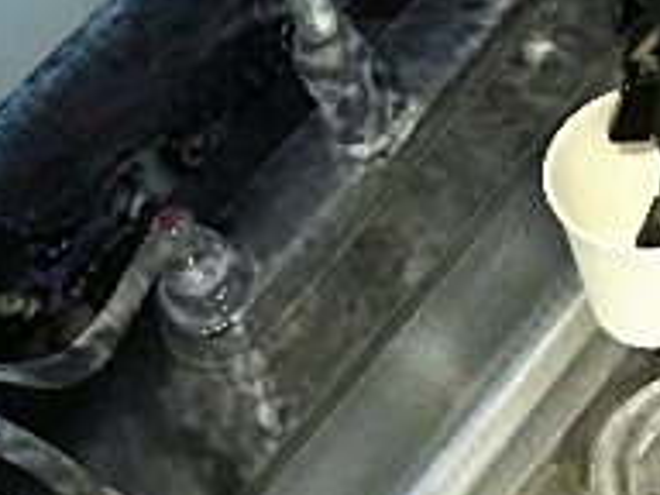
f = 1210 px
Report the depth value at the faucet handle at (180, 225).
476 mm
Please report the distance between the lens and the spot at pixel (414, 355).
535 mm
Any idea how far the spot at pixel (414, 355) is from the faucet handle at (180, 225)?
126 mm
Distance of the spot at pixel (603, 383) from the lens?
625 mm
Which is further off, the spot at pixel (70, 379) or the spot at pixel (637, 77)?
the spot at pixel (637, 77)
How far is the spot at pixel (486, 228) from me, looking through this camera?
536 mm
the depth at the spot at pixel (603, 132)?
549 mm
